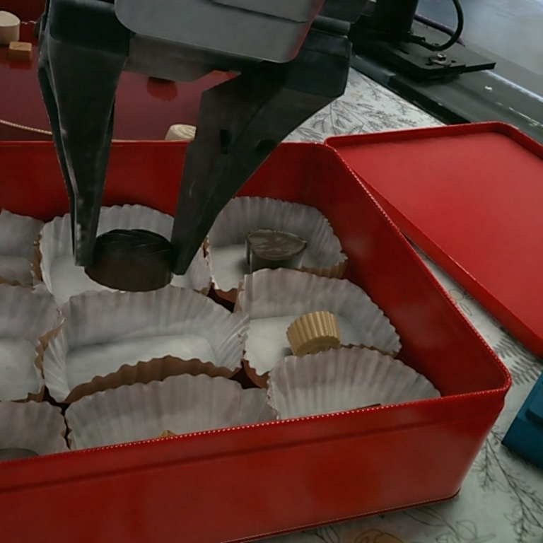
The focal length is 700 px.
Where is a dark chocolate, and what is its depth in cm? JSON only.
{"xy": [149, 263], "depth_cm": 27.7}
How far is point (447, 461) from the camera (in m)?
0.274
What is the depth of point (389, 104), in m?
0.643
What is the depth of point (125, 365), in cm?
28.8
